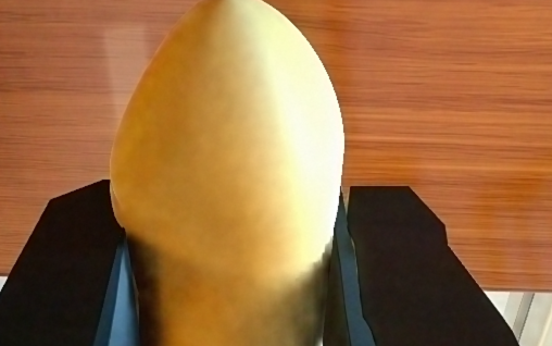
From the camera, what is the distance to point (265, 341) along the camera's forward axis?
0.329 ft

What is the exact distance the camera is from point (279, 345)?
0.101m

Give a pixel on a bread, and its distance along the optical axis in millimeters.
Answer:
(226, 281), 95 millimeters

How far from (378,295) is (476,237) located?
0.124 meters

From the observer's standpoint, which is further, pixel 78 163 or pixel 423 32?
pixel 78 163

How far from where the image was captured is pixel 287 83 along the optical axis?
0.088m

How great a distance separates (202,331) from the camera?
0.100m

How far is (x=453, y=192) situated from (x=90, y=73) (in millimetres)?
92

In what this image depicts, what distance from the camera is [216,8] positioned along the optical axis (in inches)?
3.47

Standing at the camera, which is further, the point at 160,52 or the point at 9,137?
the point at 9,137

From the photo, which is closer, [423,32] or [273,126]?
[273,126]

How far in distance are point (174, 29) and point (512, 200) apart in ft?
0.430

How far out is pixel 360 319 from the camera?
0.089 meters

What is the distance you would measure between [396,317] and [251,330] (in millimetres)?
20

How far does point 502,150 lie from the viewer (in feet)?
0.623

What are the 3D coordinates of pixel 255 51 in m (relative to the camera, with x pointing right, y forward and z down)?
(-0.002, 0.087, -0.013)

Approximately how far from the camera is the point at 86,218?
98mm

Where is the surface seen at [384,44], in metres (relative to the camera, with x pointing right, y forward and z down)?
(0.023, 0.172, -0.027)
